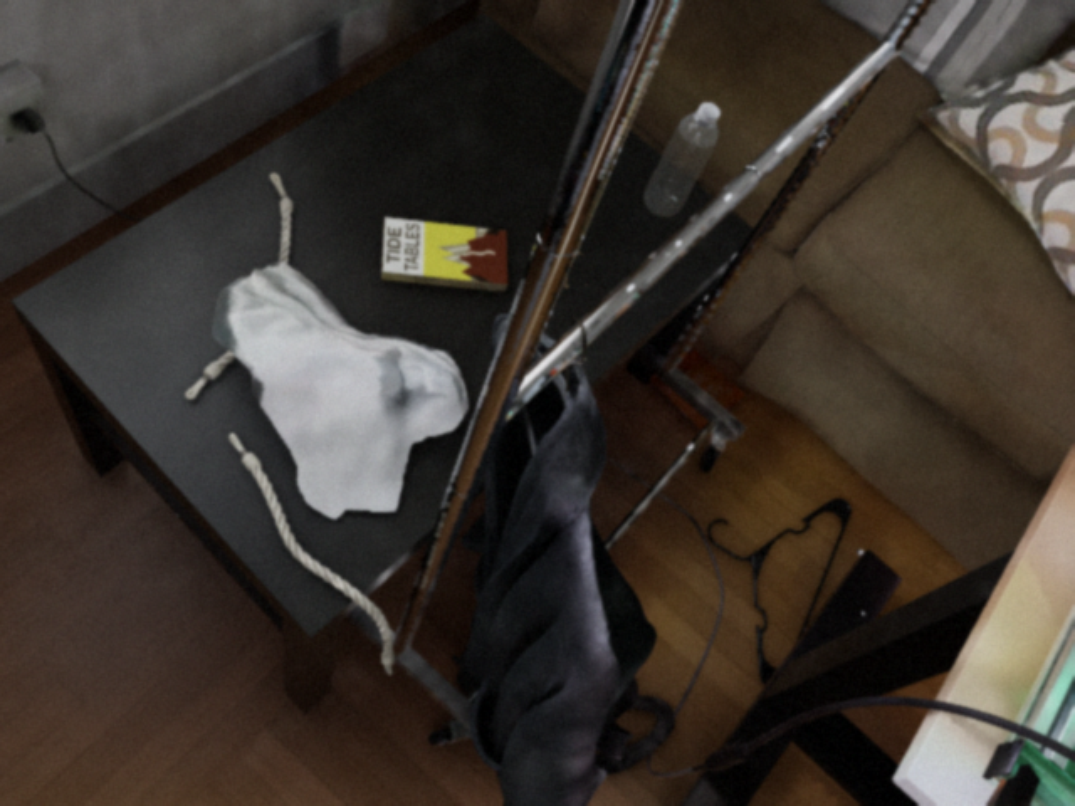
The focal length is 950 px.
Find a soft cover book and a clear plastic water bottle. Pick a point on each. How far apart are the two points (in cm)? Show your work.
Soft cover book: at (461, 266), depth ~ 128.8 cm
Clear plastic water bottle: at (682, 173), depth ~ 134.6 cm
Gap across the image ~ 33.8 cm
Depth gap = 134.6 - 128.8 = 5.8 cm
Total distance = sqrt(gap across the image**2 + depth gap**2) = sqrt(33.8**2 + 5.8**2) = 34.3 cm
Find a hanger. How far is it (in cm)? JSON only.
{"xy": [755, 558], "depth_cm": 171.2}
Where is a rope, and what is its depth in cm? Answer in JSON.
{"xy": [355, 596], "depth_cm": 105.8}
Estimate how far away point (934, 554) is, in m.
1.810
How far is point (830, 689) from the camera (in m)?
1.333
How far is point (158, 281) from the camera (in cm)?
119.5
